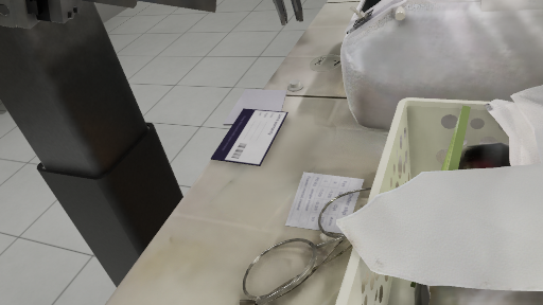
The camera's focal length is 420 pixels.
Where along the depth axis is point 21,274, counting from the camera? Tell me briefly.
Point 21,274 appears at a camera distance of 156.9cm.
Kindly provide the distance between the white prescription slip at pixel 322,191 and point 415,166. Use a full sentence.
The white prescription slip at pixel 322,191 and point 415,166 are 7.8cm apart.
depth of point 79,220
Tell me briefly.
The distance between the lens and point 79,220 is 78.9cm.
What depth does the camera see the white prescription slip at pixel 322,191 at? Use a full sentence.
The camera depth at the white prescription slip at pixel 322,191 is 36.2cm.
